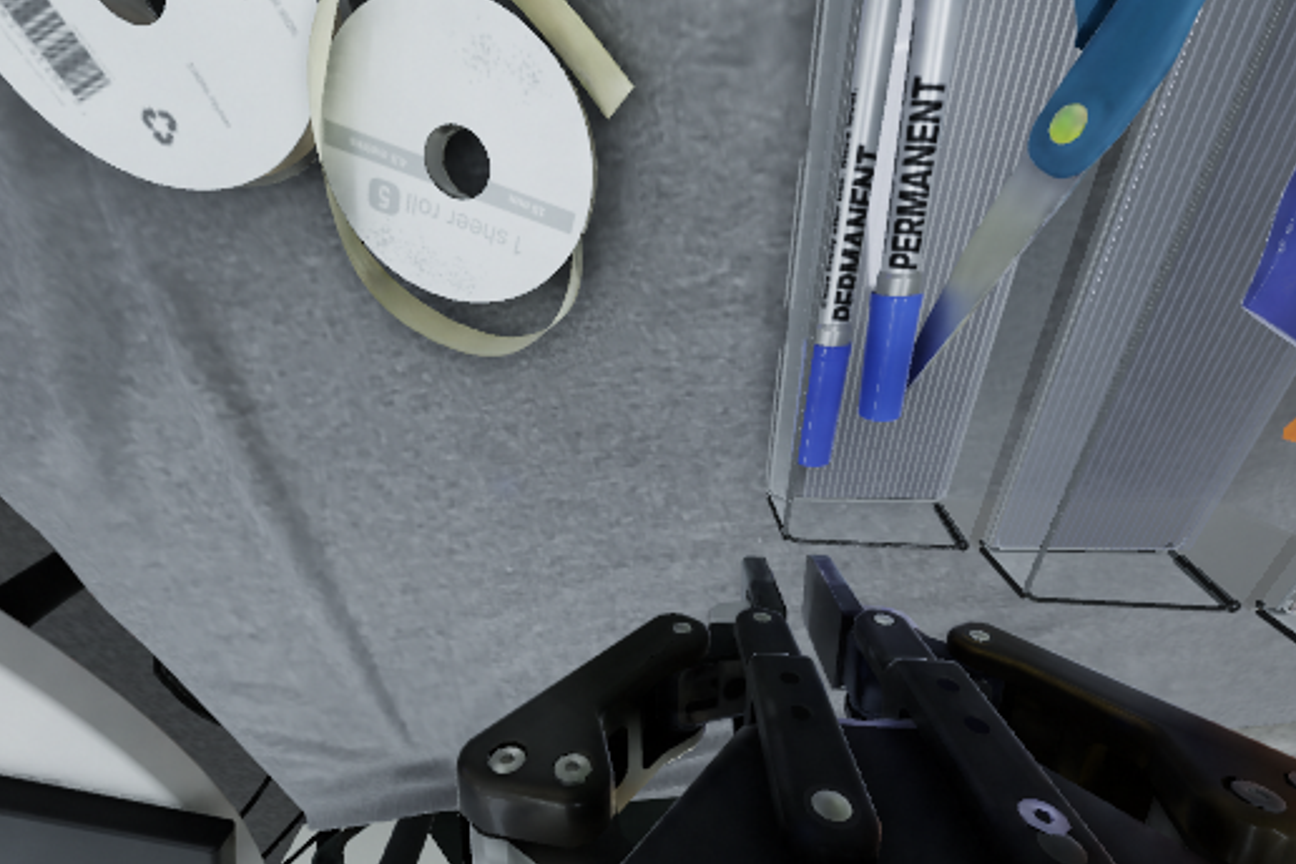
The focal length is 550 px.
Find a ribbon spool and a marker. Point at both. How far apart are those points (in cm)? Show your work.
Ribbon spool: pixel (380, 76), depth ≈ 15.6 cm
Marker: pixel (940, 3), depth ≈ 14.6 cm
Gap in the image plane ≈ 15.5 cm
Depth gap = 15.6 - 14.6 = 1.0 cm
Total distance = √(gap in the image plane² + depth gap²) = √(15.5² + 1.0²) = 15.5 cm
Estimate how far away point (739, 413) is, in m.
0.229
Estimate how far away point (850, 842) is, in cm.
6.3
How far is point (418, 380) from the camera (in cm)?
22.3
